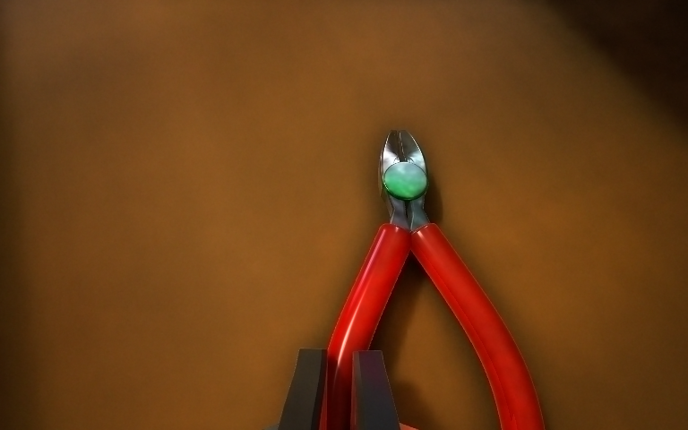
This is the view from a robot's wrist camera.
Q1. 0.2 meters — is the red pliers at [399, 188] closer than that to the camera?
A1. Yes

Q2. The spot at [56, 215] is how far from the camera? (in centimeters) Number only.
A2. 12.0

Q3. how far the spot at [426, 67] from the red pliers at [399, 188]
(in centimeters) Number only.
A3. 7.0

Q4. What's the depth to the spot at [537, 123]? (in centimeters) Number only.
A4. 13.3

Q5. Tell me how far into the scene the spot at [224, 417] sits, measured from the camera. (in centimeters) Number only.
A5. 9.4

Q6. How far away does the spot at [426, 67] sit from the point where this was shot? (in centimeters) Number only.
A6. 14.5

